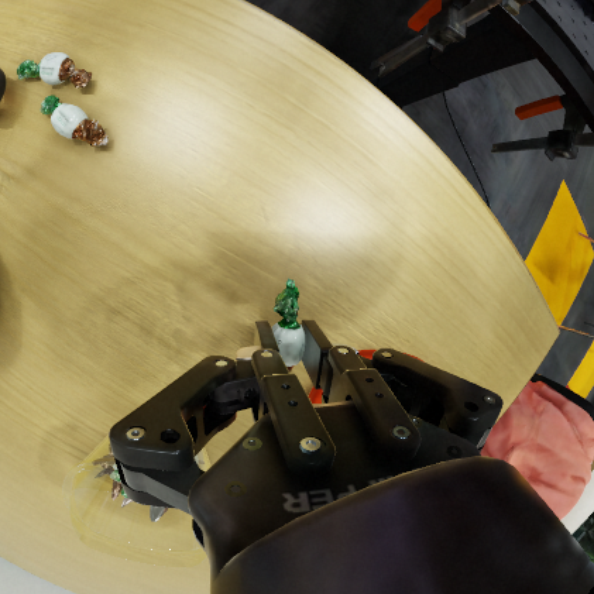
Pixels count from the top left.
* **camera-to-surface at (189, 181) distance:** 17.3 centimetres.
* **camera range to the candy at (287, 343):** 16.0 centimetres.
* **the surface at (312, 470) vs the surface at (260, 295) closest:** The surface at (312, 470).
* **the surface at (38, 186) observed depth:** 14.8 centimetres.
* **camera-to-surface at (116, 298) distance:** 18.4 centimetres.
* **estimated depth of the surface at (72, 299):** 17.7 centimetres.
